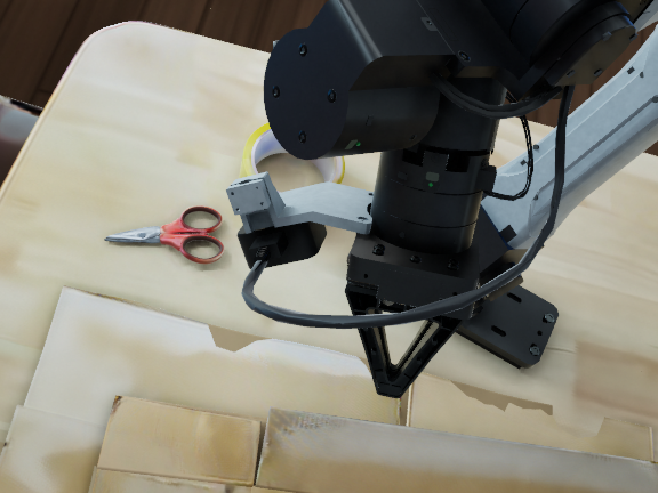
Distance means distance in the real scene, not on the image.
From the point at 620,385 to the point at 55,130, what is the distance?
0.590 meters

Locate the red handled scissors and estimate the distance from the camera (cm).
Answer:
(186, 234), 78.1 cm

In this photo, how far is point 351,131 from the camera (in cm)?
35.8

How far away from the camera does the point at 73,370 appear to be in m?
0.701

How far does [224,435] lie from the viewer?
0.684m

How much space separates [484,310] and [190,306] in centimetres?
26.9

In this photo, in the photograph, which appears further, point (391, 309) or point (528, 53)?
point (391, 309)

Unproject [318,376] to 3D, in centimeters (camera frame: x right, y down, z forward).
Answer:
(-0.9, 11.3, 74.3)

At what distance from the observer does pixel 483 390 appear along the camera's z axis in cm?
76.7

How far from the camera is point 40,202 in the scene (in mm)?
778

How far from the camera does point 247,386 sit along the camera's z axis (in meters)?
0.723

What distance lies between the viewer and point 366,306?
1.535ft

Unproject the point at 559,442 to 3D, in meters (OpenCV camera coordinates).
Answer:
(0.206, 0.176, 0.761)

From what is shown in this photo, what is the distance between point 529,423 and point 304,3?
1420mm

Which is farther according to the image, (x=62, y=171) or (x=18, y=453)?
(x=62, y=171)

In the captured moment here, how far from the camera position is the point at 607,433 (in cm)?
77.4

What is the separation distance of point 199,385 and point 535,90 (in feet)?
1.427

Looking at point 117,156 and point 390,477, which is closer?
point 390,477
